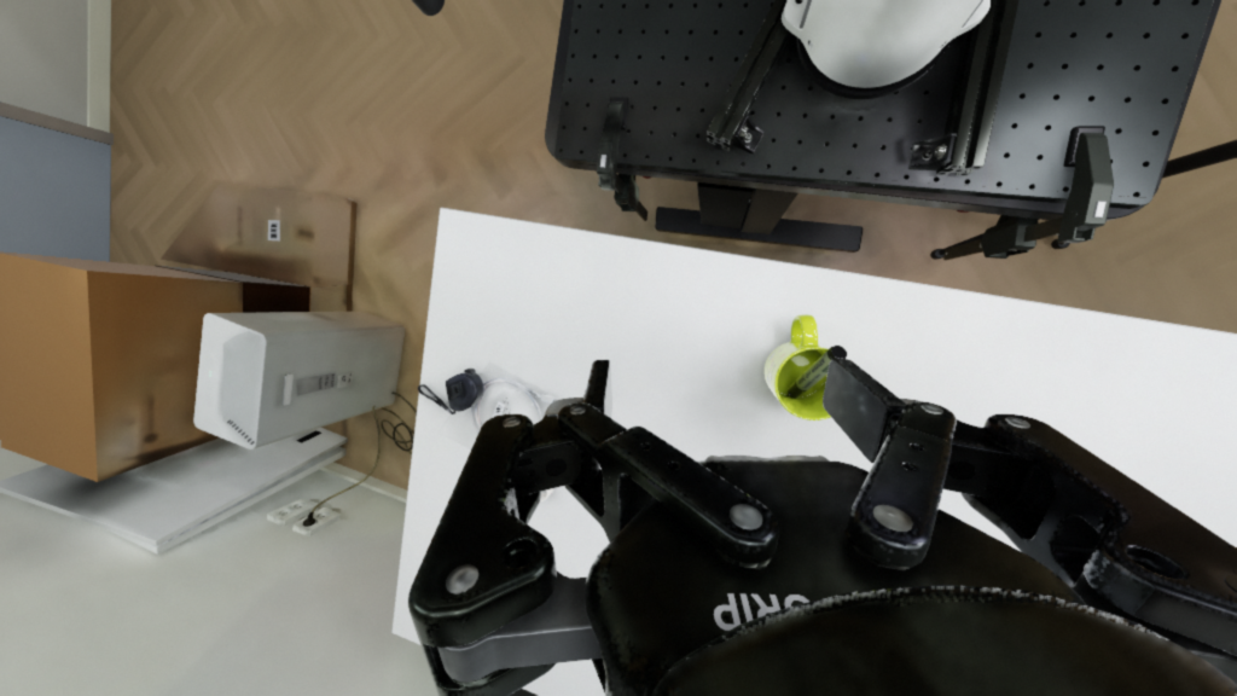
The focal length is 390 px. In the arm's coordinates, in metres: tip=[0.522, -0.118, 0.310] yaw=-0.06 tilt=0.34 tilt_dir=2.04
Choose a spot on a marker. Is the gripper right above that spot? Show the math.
Marker: at (823, 361)
Spot straight below the gripper: (709, 326)
Gap right in the picture ≈ 0.122 m
Gap up in the picture ≈ -0.035 m
Picture right, in the arm's axes = (cos(yaw), sin(yaw)) = (cos(-0.06), sin(-0.06)) = (0.998, -0.060)
Picture up, in the arm's axes = (-sin(yaw), cos(yaw)) = (0.060, 0.998)
Move = gap right × picture right + gap up × picture up = 0.122 × (0.998, -0.060) + (-0.035) × (0.060, 0.998) = (0.120, -0.042) m
Target = tip + move = (0.522, -0.118) + (0.120, -0.042) = (0.642, -0.160) m
Distance to move = √(0.120² + (-0.042)²) = 0.127 m
Lined up (within 0.02 m)? 0.127 ≥ 0.02, so no
